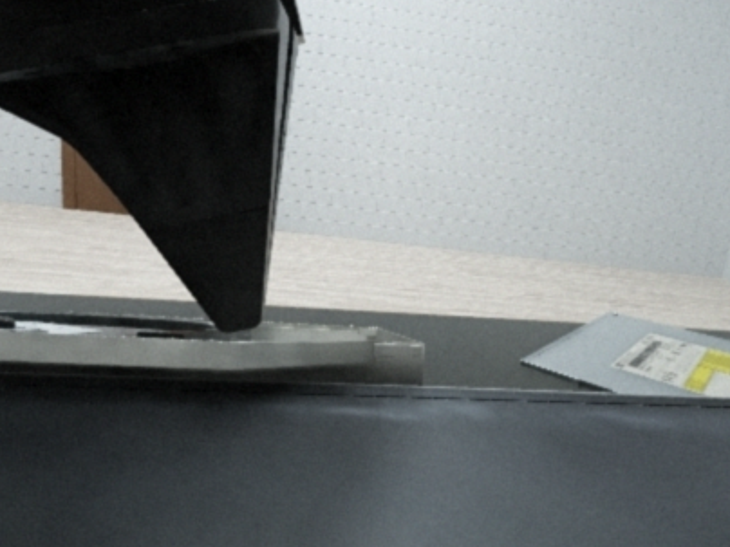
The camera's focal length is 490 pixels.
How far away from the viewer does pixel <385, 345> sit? 4.2 inches.
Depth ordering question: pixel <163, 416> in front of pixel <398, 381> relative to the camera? Yep.
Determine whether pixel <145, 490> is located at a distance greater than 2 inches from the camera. Yep.
